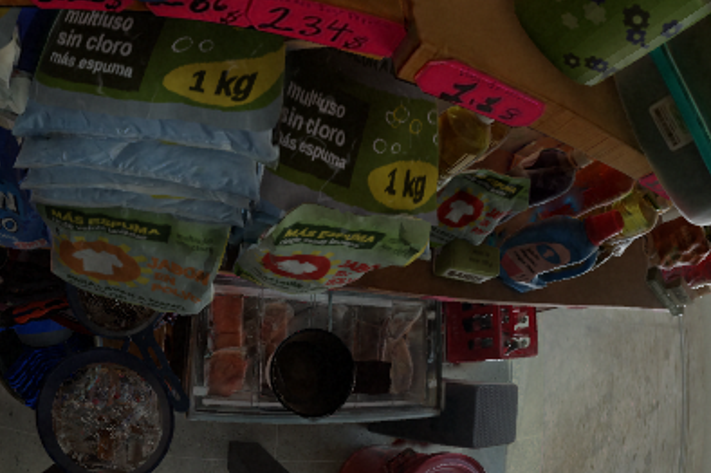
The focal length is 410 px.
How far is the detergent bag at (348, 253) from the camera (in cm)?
35.4
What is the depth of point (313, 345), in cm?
122.0
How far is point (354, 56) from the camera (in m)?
0.345
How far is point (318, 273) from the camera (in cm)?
36.9
